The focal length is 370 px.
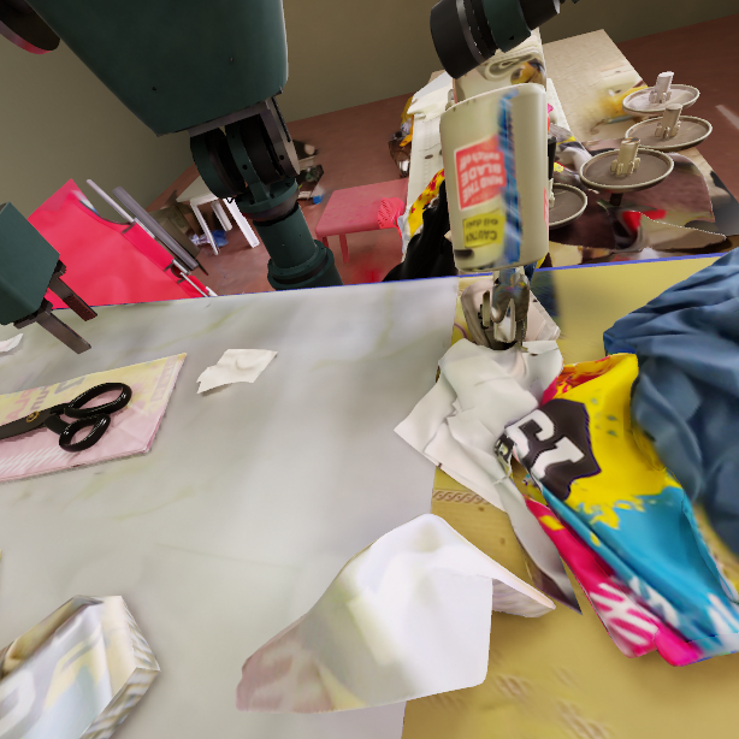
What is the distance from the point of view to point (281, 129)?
0.625m

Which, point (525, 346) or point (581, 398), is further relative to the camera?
point (525, 346)

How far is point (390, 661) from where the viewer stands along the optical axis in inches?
7.19

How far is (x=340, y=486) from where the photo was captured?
0.334m

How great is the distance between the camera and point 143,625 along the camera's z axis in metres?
0.300

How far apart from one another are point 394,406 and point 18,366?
0.648 meters

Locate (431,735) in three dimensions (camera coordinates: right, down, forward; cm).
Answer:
(3.7, 21.8, 21.8)

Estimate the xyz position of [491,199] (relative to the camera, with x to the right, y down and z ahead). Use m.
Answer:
(0.087, -0.120, 0.264)

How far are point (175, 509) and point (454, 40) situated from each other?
1.653ft

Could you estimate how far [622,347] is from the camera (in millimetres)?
314

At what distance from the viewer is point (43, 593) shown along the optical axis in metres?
0.341

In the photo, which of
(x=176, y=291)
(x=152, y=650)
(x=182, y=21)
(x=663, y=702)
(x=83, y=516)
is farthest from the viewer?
(x=176, y=291)

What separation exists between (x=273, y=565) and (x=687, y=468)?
0.307 metres

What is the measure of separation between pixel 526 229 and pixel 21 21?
2.258ft

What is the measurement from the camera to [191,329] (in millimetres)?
556

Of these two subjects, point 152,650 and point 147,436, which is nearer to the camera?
point 152,650

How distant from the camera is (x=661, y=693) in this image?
0.205 meters

